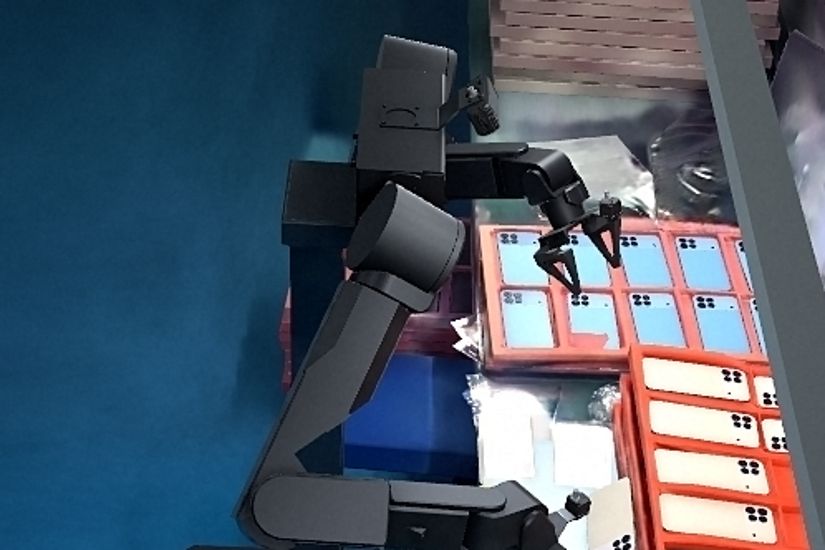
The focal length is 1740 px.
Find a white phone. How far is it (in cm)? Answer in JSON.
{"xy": [713, 376], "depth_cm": 270.3}
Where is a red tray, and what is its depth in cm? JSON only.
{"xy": [570, 350], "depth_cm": 284.6}
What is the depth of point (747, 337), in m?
2.931
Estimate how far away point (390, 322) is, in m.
2.124
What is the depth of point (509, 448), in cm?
272.0
